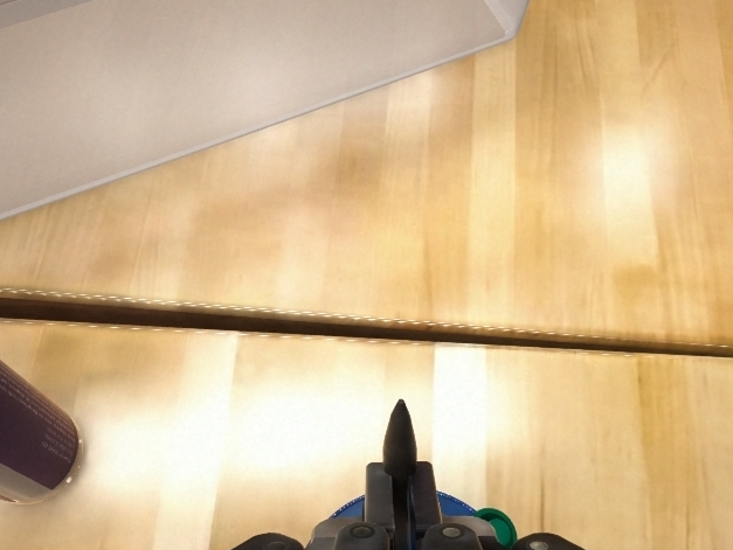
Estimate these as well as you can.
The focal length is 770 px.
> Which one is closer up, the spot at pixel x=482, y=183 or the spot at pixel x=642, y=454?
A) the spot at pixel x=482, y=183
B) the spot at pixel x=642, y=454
B) the spot at pixel x=642, y=454
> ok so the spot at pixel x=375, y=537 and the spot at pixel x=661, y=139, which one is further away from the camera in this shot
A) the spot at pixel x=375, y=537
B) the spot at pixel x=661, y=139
B) the spot at pixel x=661, y=139
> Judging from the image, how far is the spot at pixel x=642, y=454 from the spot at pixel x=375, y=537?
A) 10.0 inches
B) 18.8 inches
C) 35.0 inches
A) 10.0 inches
